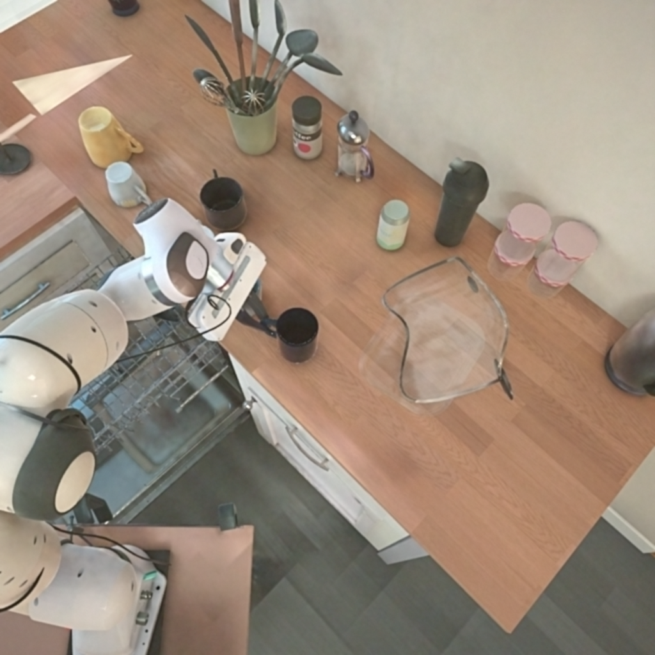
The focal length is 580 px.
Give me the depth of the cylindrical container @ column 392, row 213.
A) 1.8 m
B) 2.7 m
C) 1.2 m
C

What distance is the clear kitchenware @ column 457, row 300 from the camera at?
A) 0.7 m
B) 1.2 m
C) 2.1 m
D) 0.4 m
B

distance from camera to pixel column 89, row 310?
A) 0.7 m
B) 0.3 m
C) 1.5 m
A

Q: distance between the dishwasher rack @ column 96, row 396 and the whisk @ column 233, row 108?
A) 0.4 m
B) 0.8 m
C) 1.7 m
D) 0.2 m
B

